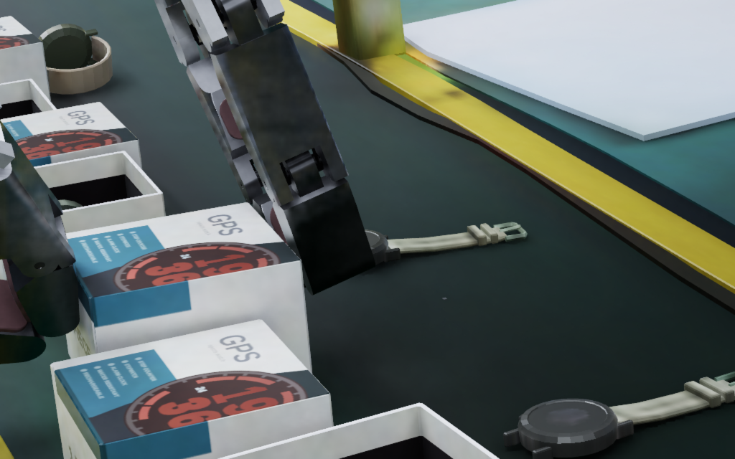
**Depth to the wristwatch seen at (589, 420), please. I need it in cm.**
That's 100.0 centimeters.

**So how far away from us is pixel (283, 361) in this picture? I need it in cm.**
It's 96.8 centimeters away.

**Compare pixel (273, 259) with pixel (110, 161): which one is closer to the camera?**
Should be pixel (273, 259).

